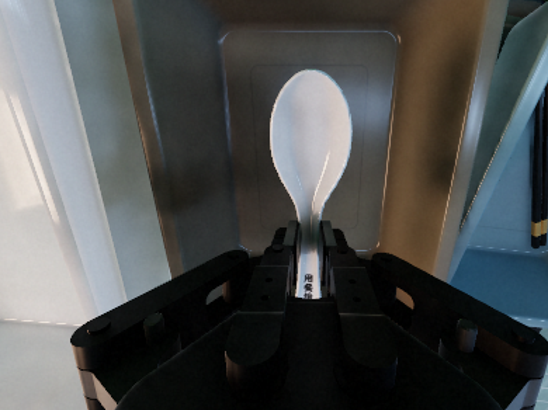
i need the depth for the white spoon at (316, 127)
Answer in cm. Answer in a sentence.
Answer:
I'd estimate 12.7 centimetres.
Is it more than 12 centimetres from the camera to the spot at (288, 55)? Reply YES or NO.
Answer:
YES
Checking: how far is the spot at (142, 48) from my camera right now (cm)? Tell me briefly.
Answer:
16.1 centimetres or so.
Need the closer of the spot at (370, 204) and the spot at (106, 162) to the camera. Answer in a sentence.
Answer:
The spot at (106, 162) is closer to the camera.
